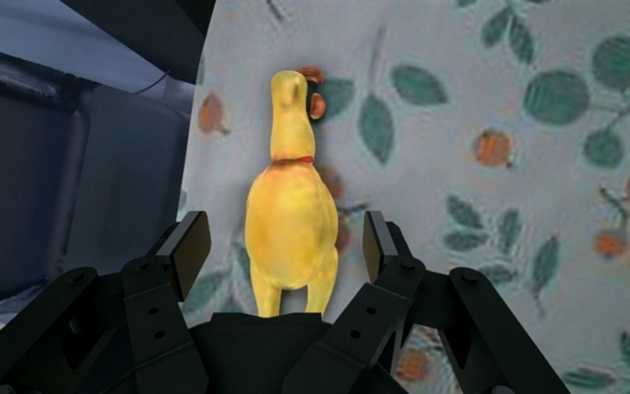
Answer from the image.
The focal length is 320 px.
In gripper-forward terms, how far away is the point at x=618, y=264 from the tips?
About 1.6 cm, forward only.
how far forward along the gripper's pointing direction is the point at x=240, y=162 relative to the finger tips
Around 4.0 cm forward.
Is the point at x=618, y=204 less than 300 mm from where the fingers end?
Yes.
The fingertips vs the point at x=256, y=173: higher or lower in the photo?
The fingertips are lower in the photo.
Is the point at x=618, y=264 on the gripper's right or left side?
It's right for the point at x=618, y=264.
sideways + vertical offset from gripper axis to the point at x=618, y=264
You'd move 18.7 cm right and 3.5 cm down.
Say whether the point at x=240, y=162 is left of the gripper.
Yes.
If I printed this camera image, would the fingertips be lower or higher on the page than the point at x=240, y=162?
In the camera image, the fingertips appear lower than the point at x=240, y=162.
